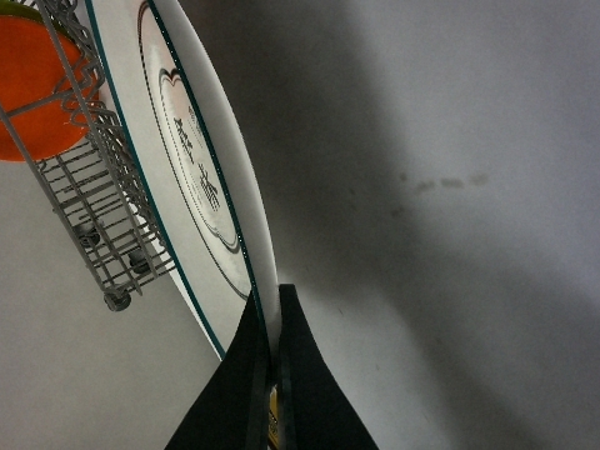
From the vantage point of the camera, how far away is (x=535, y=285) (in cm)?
10.6

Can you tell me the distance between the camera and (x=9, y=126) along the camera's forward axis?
1.155ft

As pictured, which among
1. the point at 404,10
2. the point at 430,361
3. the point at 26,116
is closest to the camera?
the point at 404,10

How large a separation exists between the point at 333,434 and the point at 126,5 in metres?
0.170

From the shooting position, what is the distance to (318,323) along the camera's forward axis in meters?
0.242

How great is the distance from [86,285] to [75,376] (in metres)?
0.140

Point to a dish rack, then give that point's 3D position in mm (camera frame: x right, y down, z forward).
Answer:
[140,264], at (-200, 49, 588)

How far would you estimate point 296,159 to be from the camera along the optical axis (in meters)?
0.176

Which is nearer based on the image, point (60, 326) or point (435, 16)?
point (435, 16)

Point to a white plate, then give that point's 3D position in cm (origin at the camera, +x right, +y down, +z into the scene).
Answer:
[161, 95], at (-5.9, -5.5, 20.1)

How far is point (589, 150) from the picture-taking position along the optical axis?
0.268 ft

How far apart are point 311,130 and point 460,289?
0.068 metres

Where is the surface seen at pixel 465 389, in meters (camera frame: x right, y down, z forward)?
(0.051, 0.051, 0.151)

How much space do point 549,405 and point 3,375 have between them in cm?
74.8

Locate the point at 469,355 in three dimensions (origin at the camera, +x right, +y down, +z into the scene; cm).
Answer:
(4.9, 3.8, 14.0)

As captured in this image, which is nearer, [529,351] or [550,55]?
[550,55]

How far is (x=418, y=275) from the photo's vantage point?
143mm

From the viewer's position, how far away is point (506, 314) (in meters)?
0.118

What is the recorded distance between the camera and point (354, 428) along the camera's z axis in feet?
0.348
